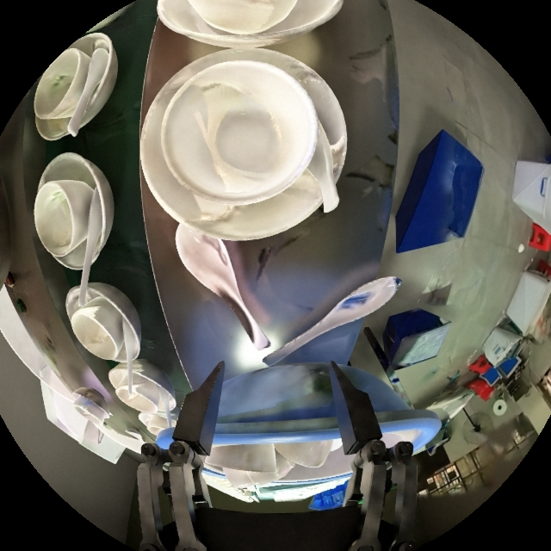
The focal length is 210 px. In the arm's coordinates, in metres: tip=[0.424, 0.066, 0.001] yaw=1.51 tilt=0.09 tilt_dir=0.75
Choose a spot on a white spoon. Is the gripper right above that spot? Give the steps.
White spoon: at (349, 312)
Spot straight below the gripper: (271, 302)
Error right in the picture ≈ 0.075 m
Error up in the picture ≈ -0.013 m
Picture right, in the arm's axes = (cos(yaw), sin(yaw)) = (cos(1.51), sin(1.51)) = (0.061, 0.998)
Picture up, in the arm's axes = (-sin(yaw), cos(yaw)) = (-0.998, 0.061)
Move = error right * picture right + error up * picture up = 0.075 * (0.061, 0.998) + (-0.013) * (-0.998, 0.061) = (0.018, 0.074) m
Goal = tip + move = (0.424, 0.066) + (0.018, 0.074) = (0.442, 0.140) m
Length of the move = sqrt(0.018^2 + 0.074^2) = 0.076 m
Lined up (within 0.02 m)? 0.076 >= 0.02, so no
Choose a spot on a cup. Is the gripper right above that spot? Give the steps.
Cup: at (239, 132)
Spot straight below the gripper: (271, 302)
Error right in the picture ≈ -0.020 m
Error up in the picture ≈ 0.136 m
Picture right, in the arm's axes = (cos(yaw), sin(yaw)) = (cos(1.51), sin(1.51)) = (0.061, 0.998)
Picture up, in the arm's axes = (-sin(yaw), cos(yaw)) = (-0.998, 0.061)
Move = error right * picture right + error up * picture up = -0.020 * (0.061, 0.998) + 0.136 * (-0.998, 0.061) = (-0.137, -0.012) m
Goal = tip + move = (0.424, 0.066) + (-0.137, -0.012) = (0.287, 0.054) m
Length of the move = sqrt((-0.137)^2 + (-0.012)^2) = 0.138 m
Lined up (within 0.02 m)? 0.138 >= 0.02, so no
